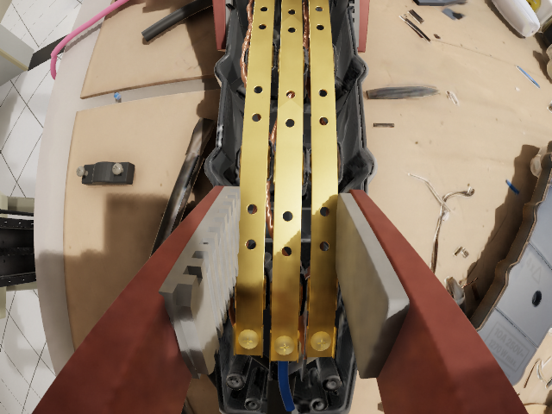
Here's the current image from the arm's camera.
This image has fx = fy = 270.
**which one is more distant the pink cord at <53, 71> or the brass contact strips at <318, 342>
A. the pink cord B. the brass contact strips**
A

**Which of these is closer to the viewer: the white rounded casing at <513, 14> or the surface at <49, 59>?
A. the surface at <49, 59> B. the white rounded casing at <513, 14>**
B

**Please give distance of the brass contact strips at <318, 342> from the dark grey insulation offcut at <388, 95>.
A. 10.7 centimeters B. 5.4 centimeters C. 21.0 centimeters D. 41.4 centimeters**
A

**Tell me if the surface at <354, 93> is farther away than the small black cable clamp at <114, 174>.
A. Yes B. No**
B

